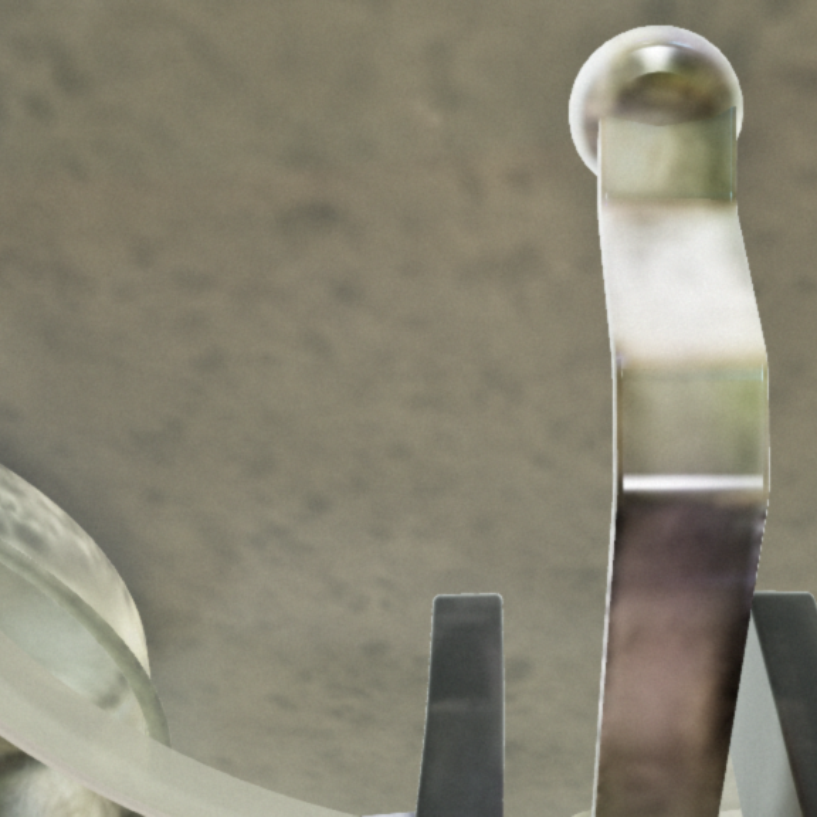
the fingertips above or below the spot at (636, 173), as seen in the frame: below
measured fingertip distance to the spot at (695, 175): 5.3cm
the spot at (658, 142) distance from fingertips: 5.5cm
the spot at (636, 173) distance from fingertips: 5.3cm
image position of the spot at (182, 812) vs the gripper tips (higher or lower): lower
